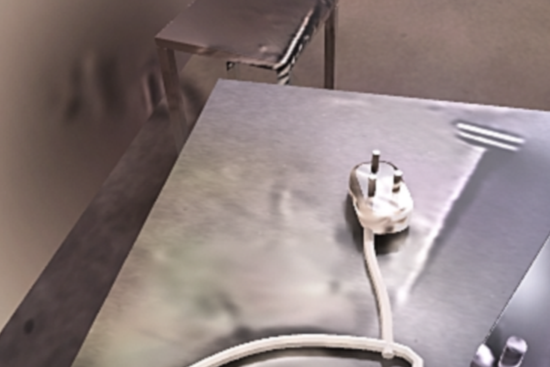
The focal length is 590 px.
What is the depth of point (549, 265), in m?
0.389
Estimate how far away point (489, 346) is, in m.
0.345
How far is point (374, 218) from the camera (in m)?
0.445
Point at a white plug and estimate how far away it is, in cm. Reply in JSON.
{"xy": [386, 211], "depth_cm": 44.6}
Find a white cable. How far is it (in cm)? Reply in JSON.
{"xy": [208, 363], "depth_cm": 37.4}
